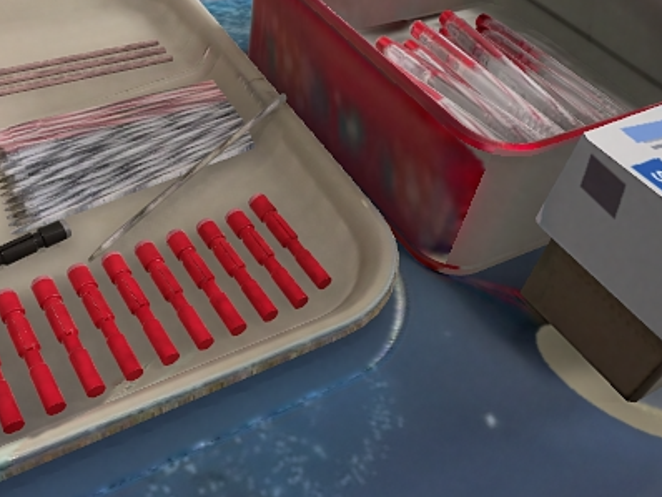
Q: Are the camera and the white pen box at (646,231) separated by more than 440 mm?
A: No
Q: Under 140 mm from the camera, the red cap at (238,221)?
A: No
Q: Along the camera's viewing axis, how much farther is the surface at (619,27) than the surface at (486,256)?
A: 103 mm
